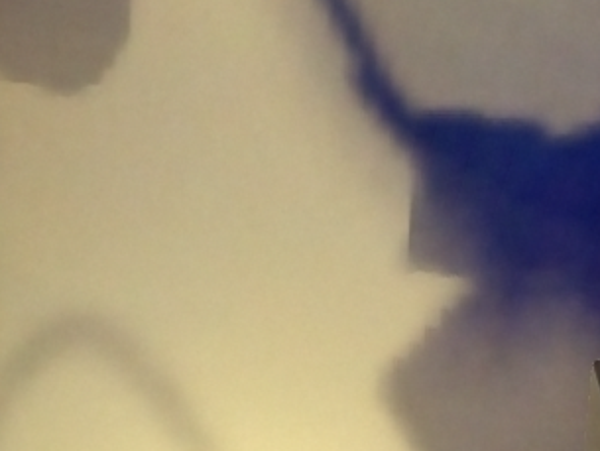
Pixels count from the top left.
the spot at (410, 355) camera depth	24.4 cm
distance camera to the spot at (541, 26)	24.2 cm
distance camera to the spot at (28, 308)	25.3 cm
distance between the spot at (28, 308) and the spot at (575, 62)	12.2 cm
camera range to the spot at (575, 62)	24.1 cm
